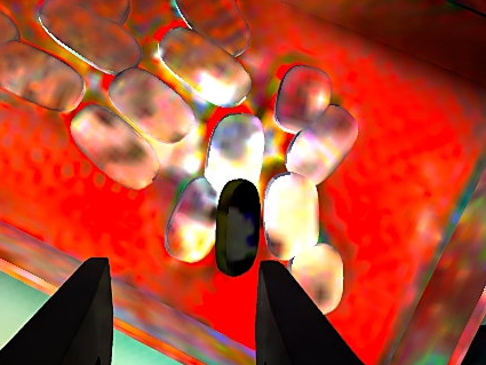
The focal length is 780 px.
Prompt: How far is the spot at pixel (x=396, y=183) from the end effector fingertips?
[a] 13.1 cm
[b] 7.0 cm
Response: b

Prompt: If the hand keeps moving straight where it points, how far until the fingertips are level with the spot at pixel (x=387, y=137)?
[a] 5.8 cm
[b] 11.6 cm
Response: a

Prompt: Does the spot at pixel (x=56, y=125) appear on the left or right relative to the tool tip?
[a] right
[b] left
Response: b

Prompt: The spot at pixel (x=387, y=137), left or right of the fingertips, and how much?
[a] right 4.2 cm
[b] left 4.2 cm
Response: a

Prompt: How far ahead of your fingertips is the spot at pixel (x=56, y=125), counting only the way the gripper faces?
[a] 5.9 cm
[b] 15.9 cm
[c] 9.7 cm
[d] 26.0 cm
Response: a

